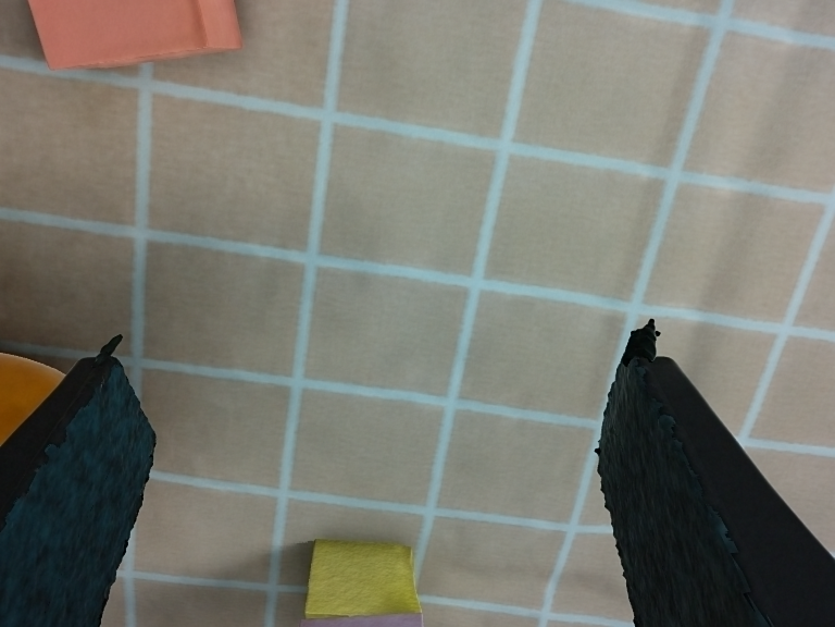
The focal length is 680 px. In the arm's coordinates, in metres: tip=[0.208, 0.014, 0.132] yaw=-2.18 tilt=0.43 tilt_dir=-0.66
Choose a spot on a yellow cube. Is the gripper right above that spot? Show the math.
Yellow cube: pixel (376, 567)
Going straight down, the gripper lands at: (387, 223)
Gap right in the image ≈ -0.005 m
Gap up in the image ≈ -0.107 m
Image right, in the arm's axes = (cos(yaw), sin(yaw)) = (cos(-2.18), sin(-2.18)) = (-0.572, -0.820)
Image up, in the arm's axes = (-sin(yaw), cos(yaw)) = (0.820, -0.572)
Move = gap right × image right + gap up × image up = -0.005 × (-0.572, -0.820) + (-0.107) × (0.820, -0.572) = (-0.085, 0.065) m
Goal = tip + move = (0.208, 0.014) + (-0.085, 0.065) = (0.123, 0.079) m
Length of the move = √((-0.085)² + 0.065²) = 0.107 m
Lined up (within 0.02 m)? 0.107 ≥ 0.02, so no
